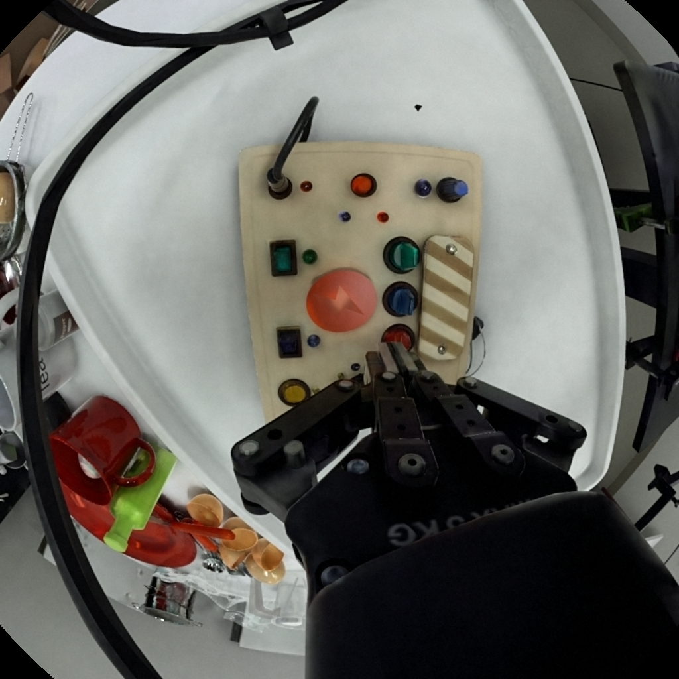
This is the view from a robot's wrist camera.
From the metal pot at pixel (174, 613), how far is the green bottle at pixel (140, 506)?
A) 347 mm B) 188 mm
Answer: A) 347 mm
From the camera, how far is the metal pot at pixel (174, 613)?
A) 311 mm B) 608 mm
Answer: A) 311 mm
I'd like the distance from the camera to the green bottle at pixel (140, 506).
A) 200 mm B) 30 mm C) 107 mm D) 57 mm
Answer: A) 200 mm
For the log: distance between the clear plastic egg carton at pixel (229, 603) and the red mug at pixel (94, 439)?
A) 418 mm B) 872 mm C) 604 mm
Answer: A) 418 mm
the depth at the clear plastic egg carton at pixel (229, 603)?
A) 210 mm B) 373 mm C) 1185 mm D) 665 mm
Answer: B) 373 mm
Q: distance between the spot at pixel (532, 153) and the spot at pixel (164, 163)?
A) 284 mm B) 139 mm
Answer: A) 284 mm
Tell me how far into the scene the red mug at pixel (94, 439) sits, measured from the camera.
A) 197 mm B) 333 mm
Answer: A) 197 mm
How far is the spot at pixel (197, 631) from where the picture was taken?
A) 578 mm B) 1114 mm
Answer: A) 578 mm
